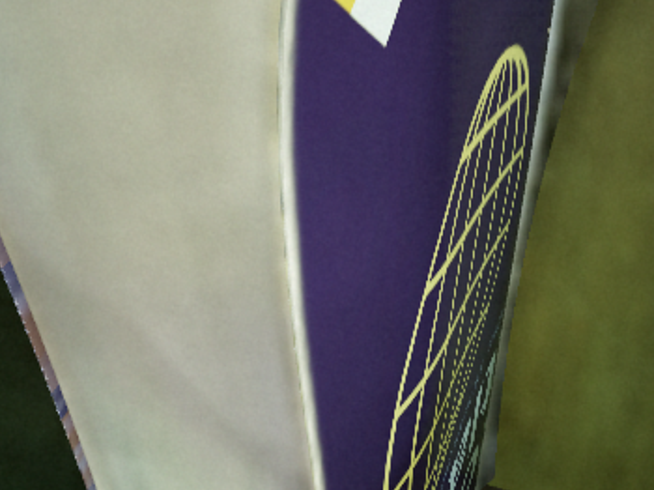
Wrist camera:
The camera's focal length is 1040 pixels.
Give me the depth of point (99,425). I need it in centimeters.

Approx. 9.8 cm

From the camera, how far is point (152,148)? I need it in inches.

Approx. 2.7 in

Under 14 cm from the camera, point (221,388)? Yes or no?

Yes

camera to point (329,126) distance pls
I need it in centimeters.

Approx. 6.8 cm

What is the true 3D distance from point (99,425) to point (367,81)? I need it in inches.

Approx. 1.8 in

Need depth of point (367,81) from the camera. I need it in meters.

Approx. 0.071 m

